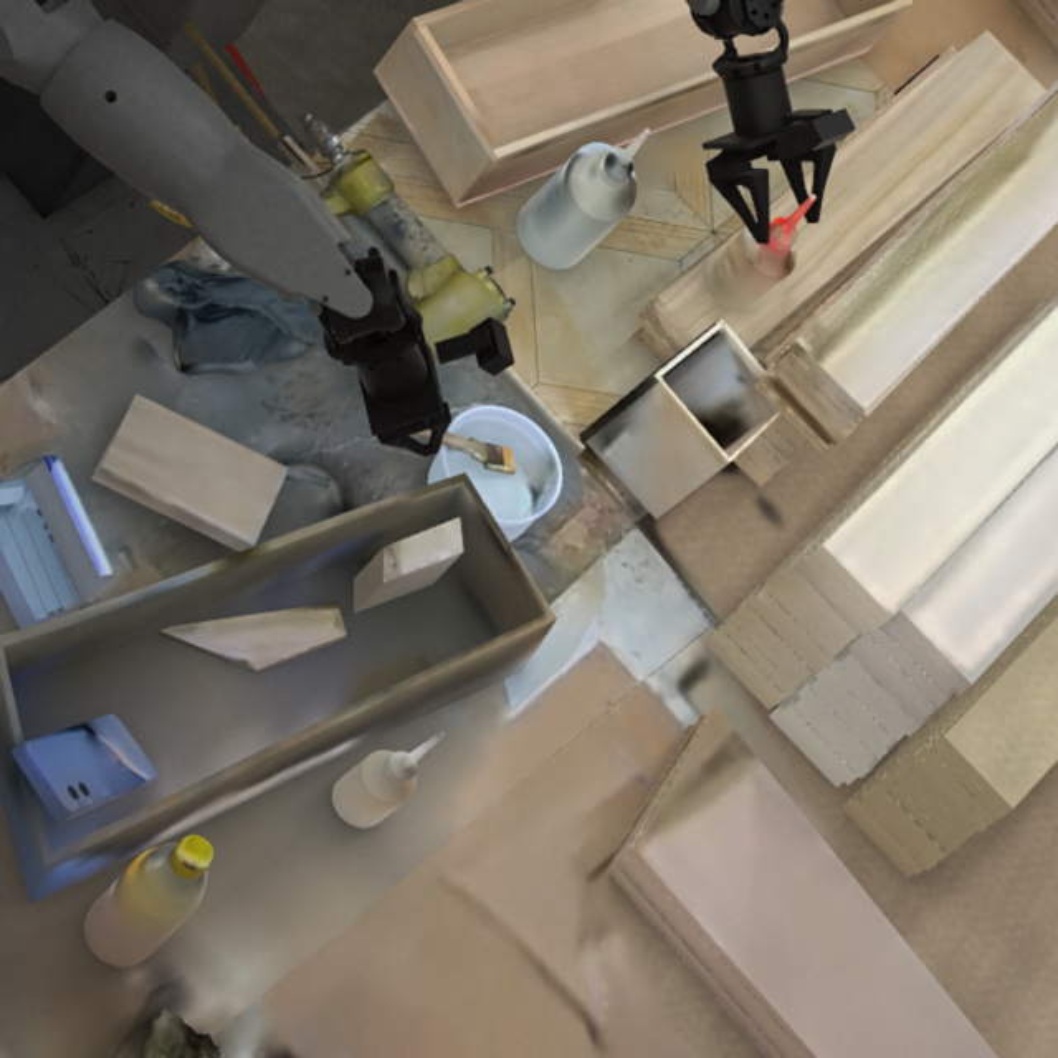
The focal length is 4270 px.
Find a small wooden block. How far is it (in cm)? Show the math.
Pixel: (242, 485)
Endpoints: (112, 435), (269, 512)
Size in pixels = √((269 − 112)² + (512 − 435)²) = 175 px
Actual size ≈ 15.1 cm
Depth = focal length × actual size / size in pixels = 4270 × 15.1 / 175 = 368.4 cm
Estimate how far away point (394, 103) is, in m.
4.05
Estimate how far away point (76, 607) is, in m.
3.65
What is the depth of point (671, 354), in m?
4.05
